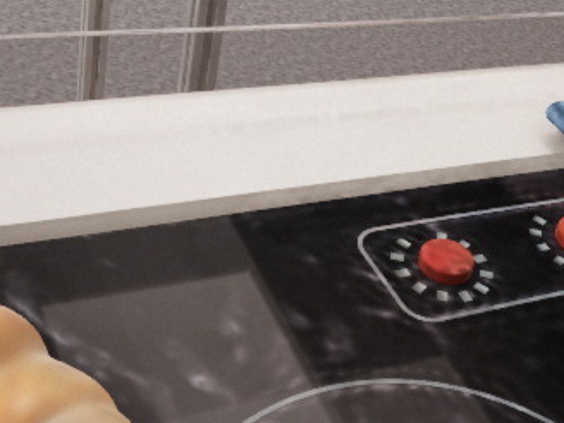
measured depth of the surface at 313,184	24.0 centimetres
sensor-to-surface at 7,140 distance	24.2 centimetres
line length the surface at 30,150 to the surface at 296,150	6.0 centimetres
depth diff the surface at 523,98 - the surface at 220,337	9.6 centimetres
